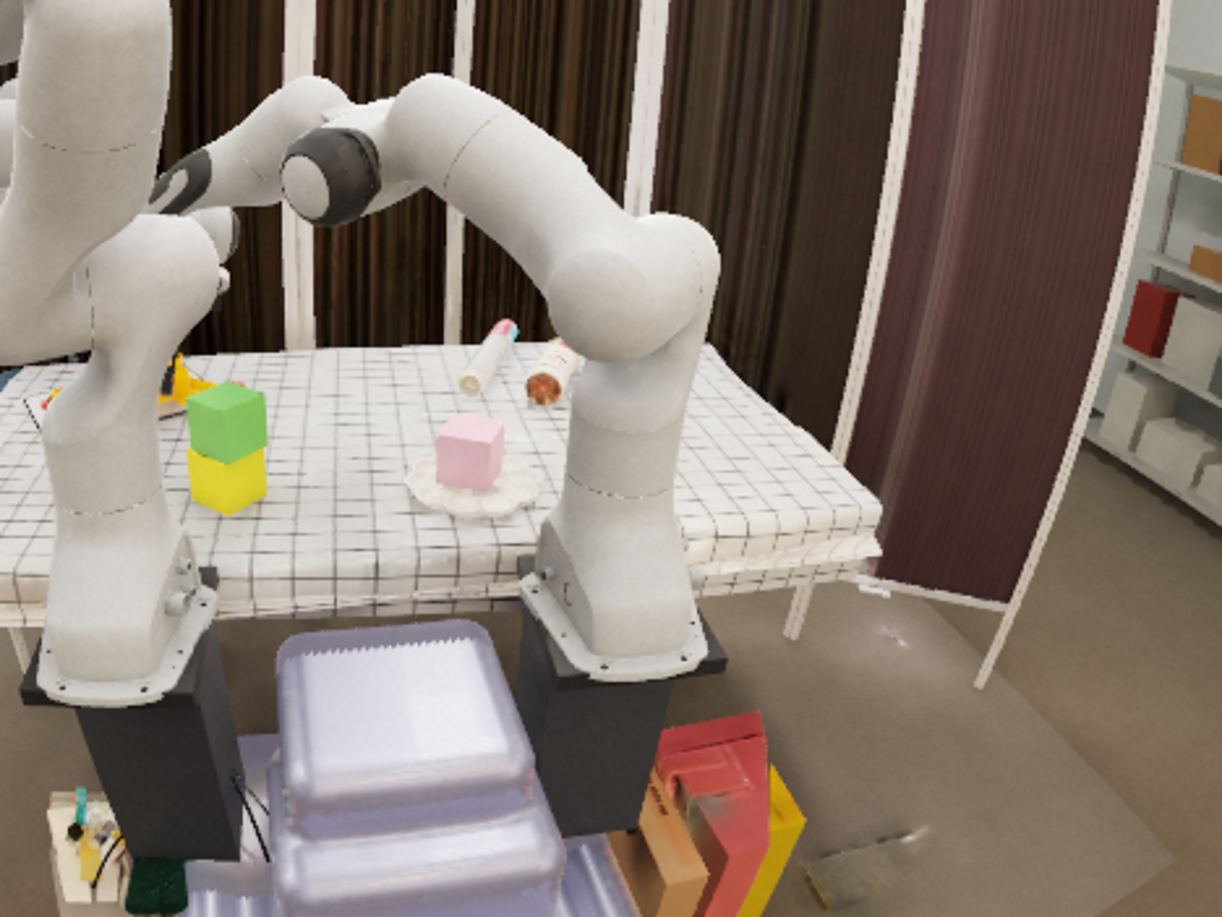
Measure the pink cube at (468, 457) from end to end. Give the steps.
Actual size ≈ 9.0 cm
Opposite edges: (464, 488), (474, 418)
Apparent size = √((474 - 464)² + (488 - 418)²) = 71 px
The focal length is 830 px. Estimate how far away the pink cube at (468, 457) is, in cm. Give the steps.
Distance from the camera = focal length × actual size / apparent size = 830 × 9.0 / 71 = 105.2 cm
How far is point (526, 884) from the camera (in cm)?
62.3
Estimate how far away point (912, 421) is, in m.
1.659
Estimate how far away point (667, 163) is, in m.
1.619
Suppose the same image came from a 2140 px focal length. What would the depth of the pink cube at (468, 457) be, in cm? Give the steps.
Distance from the camera = focal length × actual size / apparent size = 2140 × 9.0 / 71 = 271.3 cm
